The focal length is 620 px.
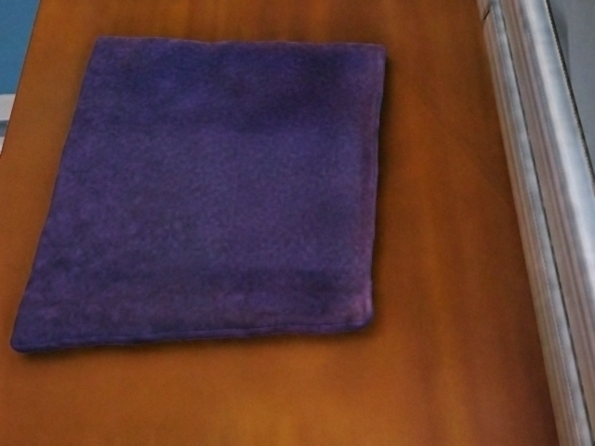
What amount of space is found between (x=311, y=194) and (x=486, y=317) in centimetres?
6.2

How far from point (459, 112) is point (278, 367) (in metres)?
0.105

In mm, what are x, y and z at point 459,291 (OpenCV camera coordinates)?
(47, 20, 181)

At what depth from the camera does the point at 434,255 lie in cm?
18.6

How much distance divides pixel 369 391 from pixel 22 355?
3.90 inches

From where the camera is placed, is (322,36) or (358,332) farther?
(322,36)

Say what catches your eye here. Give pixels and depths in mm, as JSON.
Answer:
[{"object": "purple cloth", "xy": [166, 200], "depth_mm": 193}]

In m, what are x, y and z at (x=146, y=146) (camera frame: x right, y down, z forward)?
(-0.049, -0.025, 0.201)

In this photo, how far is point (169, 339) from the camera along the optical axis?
175 millimetres

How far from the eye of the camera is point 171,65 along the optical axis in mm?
218

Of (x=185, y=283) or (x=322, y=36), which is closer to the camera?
(x=185, y=283)

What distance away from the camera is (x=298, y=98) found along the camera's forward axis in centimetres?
20.7

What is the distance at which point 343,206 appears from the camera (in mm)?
188

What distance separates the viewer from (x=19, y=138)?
21.5 centimetres

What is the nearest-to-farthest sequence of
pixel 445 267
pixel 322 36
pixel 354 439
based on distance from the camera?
pixel 354 439
pixel 445 267
pixel 322 36

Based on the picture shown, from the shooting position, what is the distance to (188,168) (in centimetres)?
19.7

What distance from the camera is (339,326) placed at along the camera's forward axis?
0.171m
